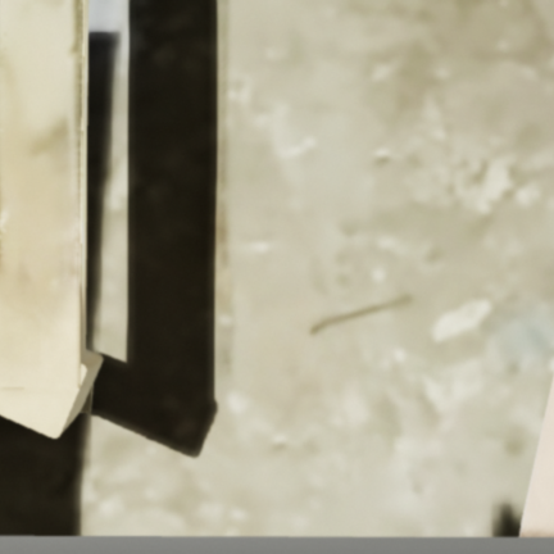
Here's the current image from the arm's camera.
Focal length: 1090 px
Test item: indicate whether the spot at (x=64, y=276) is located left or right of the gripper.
left
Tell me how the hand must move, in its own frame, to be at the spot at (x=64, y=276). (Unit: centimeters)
2.6 cm to the left; 16.0 cm down; 35.8 cm forward
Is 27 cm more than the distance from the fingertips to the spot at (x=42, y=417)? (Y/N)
N
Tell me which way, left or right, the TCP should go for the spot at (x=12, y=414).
left
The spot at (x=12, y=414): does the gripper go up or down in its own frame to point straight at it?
down
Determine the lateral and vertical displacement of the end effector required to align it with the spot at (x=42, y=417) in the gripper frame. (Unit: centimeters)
3.6 cm to the left; 21.7 cm down
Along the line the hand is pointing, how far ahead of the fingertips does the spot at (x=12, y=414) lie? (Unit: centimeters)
approx. 32.9 cm
